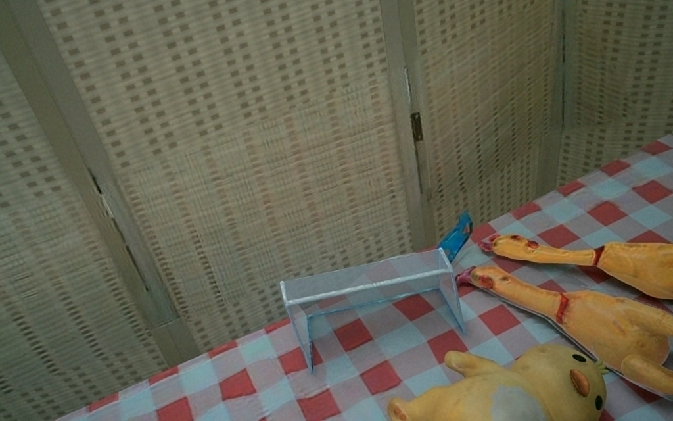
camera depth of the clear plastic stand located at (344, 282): 28.7 in
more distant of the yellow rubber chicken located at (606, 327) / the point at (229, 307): the point at (229, 307)
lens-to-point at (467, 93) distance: 45.8 in
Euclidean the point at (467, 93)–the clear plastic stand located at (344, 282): 22.7 in
